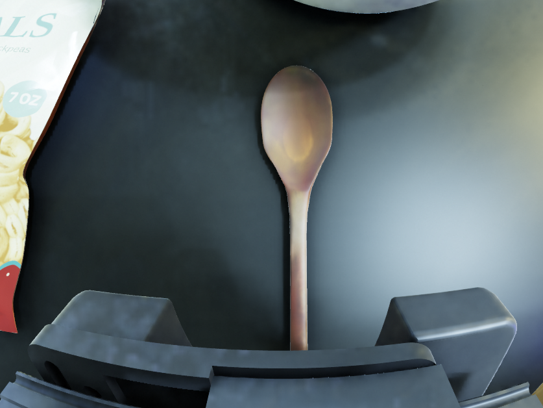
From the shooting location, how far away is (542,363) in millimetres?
145

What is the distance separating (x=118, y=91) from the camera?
193 millimetres

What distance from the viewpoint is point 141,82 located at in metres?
0.192

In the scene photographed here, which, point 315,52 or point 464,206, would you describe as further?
point 315,52

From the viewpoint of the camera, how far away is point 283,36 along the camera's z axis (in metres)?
0.189

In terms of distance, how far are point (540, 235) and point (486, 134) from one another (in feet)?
0.251

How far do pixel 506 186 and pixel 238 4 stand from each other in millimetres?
218

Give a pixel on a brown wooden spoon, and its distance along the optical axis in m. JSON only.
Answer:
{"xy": [294, 101], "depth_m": 0.174}

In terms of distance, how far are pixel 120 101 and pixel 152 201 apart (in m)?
0.074

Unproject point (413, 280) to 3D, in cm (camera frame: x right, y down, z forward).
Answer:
(7.8, 4.3, 16.2)

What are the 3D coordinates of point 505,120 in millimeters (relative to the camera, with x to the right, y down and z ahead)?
(155, -54, 170)

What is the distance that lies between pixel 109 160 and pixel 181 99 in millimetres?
60

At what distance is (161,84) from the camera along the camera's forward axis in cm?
19.1

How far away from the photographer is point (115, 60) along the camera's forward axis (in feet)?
0.647

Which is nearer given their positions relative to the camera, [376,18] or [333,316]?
[333,316]

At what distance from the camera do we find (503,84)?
173 mm

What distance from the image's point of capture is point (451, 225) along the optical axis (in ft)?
0.540
